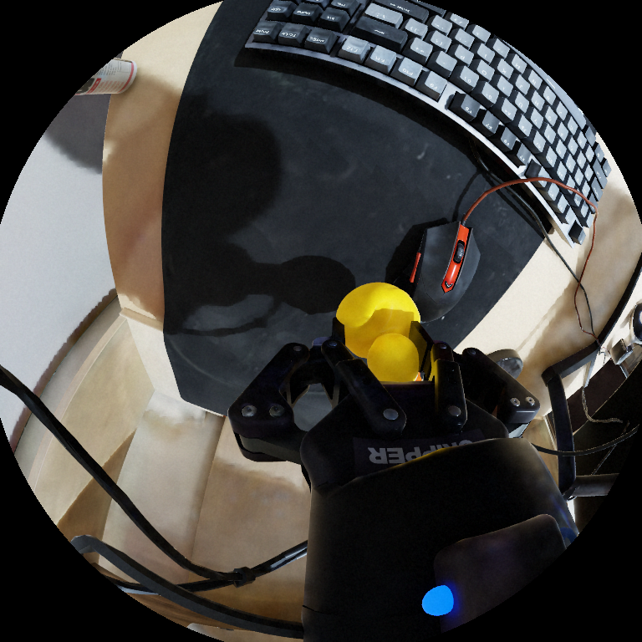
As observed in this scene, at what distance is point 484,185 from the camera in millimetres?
149

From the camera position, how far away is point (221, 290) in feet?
0.825

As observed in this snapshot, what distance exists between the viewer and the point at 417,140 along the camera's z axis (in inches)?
5.36

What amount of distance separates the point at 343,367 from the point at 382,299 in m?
0.064

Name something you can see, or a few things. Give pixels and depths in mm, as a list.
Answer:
- cable [472,206]: 153 mm

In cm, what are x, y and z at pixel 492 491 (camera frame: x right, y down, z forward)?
(3.0, 3.0, 2.5)

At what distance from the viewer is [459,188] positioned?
157mm

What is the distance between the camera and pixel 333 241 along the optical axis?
0.206m

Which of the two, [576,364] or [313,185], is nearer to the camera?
[313,185]

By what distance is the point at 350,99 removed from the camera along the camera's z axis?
119 mm

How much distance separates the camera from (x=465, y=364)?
0.112 metres

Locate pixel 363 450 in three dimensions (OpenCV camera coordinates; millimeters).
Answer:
(13, 41, 64)

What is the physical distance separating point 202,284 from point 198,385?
22.7cm

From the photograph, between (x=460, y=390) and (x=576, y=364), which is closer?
(x=460, y=390)

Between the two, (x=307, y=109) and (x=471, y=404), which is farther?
(x=307, y=109)

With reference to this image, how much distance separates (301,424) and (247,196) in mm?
414

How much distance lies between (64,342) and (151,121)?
2.184 feet

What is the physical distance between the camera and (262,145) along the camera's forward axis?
0.149 metres
